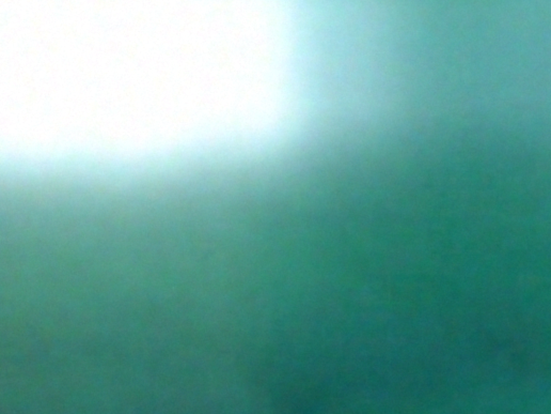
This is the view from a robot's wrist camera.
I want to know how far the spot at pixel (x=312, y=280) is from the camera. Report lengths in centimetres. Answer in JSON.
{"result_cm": 12.2}
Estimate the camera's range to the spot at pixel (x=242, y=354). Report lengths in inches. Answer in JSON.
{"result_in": 4.9}
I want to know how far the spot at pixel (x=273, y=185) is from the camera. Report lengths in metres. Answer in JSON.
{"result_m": 0.120}
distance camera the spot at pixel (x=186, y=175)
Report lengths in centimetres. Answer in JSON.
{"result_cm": 12.0}
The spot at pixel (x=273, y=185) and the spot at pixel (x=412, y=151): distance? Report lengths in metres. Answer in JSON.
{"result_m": 0.017}
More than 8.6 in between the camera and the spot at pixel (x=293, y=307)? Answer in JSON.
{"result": false}
